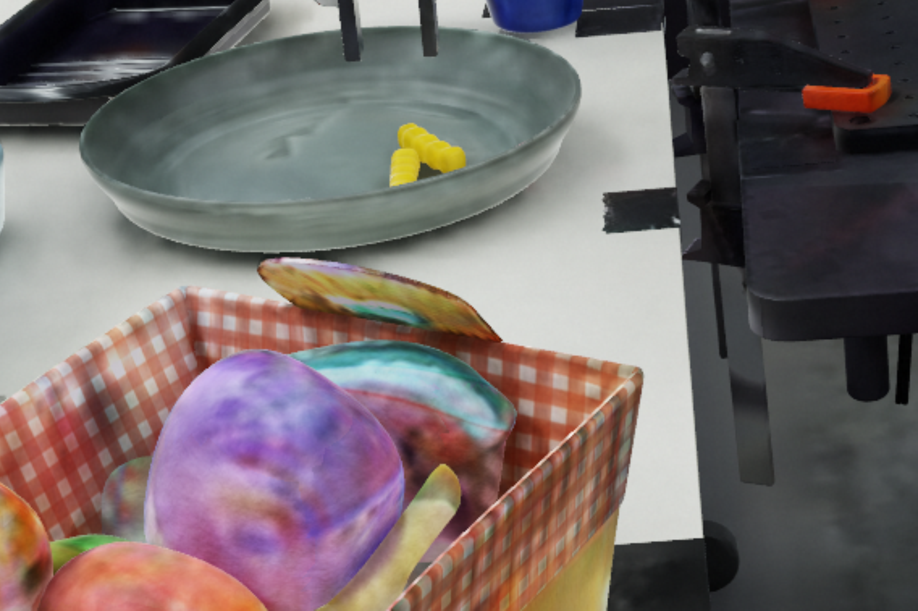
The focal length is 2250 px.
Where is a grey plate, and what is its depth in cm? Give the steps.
Location: (319, 167)
Endpoints: (85, 170), (578, 108)
Span in the image = √((578 - 85)² + (170 - 108)²) = 497 px
Physical span ≈ 24.4 cm
Depth = focal length · physical span / span in the image = 2250 · 24.4 / 497 = 110.5 cm
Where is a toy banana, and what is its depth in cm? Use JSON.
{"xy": [433, 508], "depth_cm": 65.4}
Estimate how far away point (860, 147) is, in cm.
107.0
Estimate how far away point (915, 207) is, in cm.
100.4
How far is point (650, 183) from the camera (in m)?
1.07
